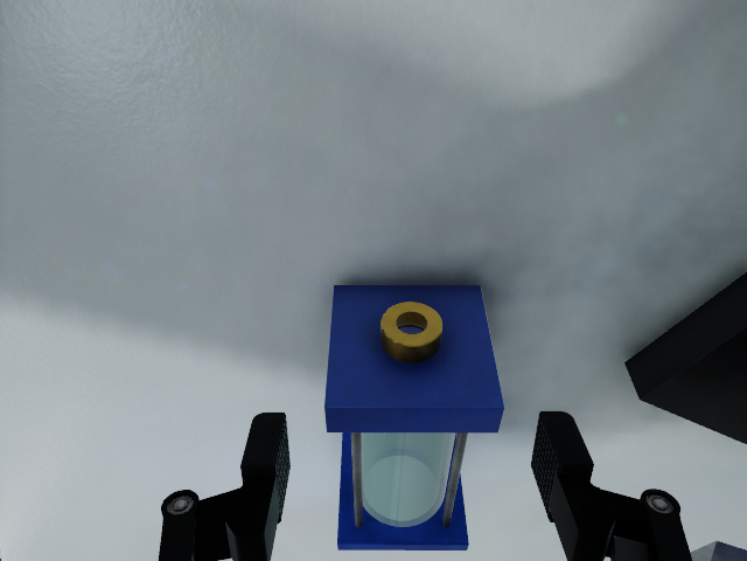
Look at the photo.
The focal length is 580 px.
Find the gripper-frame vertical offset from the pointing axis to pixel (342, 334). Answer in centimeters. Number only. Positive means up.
1.4

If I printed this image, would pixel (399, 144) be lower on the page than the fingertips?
no

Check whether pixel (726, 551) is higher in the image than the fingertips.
no

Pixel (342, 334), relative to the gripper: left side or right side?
left

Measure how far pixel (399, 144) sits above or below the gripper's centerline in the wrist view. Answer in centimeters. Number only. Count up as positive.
6.7

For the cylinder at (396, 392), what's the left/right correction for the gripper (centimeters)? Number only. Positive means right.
-0.4

